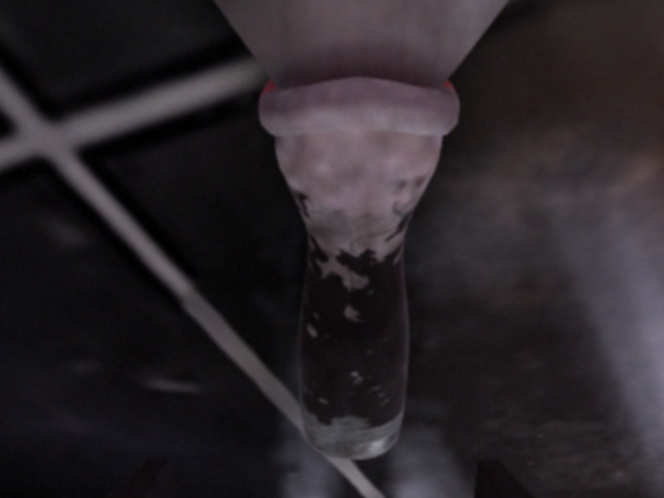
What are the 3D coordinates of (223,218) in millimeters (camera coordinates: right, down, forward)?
(-24, -7, 136)

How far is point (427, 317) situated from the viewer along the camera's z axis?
0.164 m

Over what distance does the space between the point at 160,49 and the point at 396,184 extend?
4.6cm

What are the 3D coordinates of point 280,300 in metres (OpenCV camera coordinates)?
(-0.013, 0.013, 0.159)

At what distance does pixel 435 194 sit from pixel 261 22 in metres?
0.056

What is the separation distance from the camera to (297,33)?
9.1 centimetres

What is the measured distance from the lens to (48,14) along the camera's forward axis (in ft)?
0.327

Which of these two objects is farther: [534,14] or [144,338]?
[144,338]

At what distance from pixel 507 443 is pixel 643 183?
0.125 metres

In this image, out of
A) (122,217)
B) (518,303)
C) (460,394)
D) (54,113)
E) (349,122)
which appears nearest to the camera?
(349,122)

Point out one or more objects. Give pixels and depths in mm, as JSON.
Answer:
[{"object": "putty knife", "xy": [356, 122], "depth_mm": 93}]

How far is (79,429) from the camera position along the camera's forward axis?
0.216 meters

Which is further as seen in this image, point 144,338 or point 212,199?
point 144,338

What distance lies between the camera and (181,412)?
206mm

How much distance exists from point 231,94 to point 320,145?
0.079 feet

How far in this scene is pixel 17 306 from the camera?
0.162 meters

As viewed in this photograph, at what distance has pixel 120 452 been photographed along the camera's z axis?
0.754 ft

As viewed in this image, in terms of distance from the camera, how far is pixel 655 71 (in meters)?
0.107
